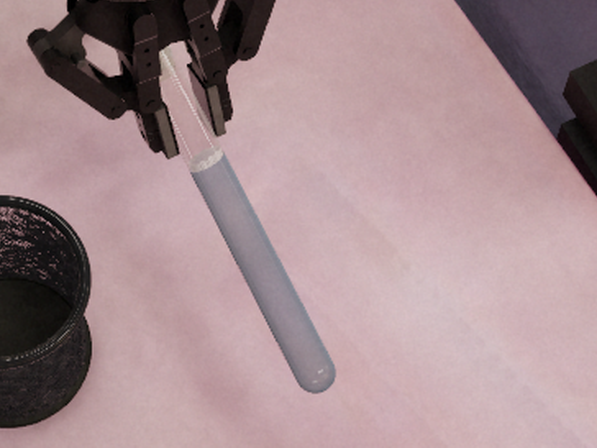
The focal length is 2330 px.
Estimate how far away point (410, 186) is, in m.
1.258
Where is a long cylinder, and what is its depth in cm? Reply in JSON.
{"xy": [297, 355], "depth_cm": 113.2}
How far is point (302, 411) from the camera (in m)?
1.197
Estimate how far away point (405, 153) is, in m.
1.267
